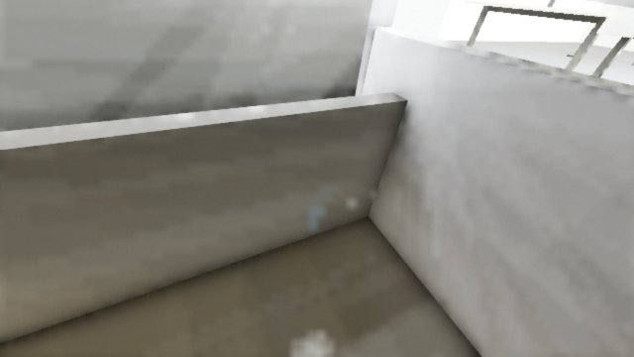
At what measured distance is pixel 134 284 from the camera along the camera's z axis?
0.11 meters

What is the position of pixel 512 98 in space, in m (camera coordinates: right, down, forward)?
(0.066, -0.027, 0.077)

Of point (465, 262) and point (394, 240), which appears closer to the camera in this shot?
point (465, 262)

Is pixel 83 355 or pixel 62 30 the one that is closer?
pixel 62 30

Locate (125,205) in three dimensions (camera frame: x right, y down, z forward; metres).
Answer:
(-0.072, 0.010, 0.086)

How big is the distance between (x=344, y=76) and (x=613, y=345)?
143mm

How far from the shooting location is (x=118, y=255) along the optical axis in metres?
0.10

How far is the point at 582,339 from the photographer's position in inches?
2.90

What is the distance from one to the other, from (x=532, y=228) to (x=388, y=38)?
0.350ft

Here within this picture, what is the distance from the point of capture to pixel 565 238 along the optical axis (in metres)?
0.07

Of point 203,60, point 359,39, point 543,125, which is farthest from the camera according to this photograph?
point 359,39

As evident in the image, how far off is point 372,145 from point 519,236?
0.238 ft

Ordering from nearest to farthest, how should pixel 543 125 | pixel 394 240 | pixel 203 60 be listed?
pixel 543 125
pixel 203 60
pixel 394 240

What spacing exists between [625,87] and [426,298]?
11.6cm

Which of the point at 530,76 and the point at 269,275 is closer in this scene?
the point at 530,76

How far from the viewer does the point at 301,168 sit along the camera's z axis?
113mm

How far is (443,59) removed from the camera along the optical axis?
0.10m

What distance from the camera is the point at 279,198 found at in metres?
0.12

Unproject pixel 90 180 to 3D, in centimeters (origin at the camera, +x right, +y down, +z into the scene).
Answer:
(-7.5, 0.1, 7.6)

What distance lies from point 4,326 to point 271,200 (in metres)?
0.12

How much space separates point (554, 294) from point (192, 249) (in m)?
0.15

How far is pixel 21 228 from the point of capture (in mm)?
75

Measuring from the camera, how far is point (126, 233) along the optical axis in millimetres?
93
